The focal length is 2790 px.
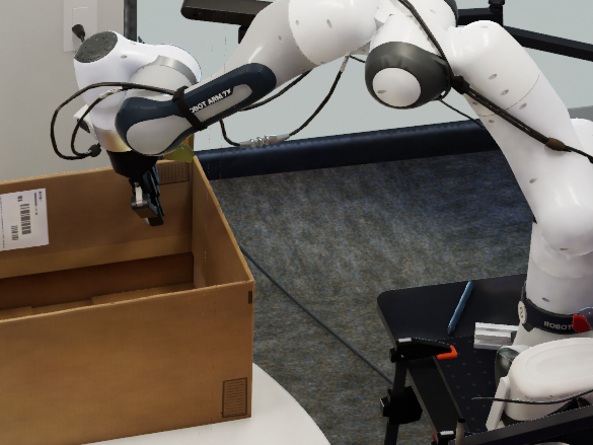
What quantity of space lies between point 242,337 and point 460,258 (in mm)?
1720

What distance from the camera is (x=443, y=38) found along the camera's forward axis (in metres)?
3.899

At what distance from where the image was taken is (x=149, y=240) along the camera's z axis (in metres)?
4.496

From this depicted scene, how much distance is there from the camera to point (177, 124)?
13.101ft

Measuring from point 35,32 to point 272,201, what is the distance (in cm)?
65.9

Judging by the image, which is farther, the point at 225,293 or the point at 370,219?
the point at 370,219

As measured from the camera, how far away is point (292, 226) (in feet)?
19.560

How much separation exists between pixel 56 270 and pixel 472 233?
5.524ft

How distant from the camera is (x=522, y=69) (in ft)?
12.796

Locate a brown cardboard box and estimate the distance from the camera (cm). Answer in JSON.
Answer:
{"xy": [84, 338], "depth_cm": 414.4}

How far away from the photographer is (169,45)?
13.417 feet

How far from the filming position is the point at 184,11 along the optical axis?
4.218 meters

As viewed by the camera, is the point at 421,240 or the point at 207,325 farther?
the point at 421,240

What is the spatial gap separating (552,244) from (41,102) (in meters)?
2.120

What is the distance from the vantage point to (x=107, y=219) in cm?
445.2

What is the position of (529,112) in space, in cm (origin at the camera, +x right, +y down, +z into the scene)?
(32.7, -15.5, 391.4)

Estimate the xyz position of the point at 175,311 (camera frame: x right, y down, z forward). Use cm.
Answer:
(-18.0, 13.3, 416.6)
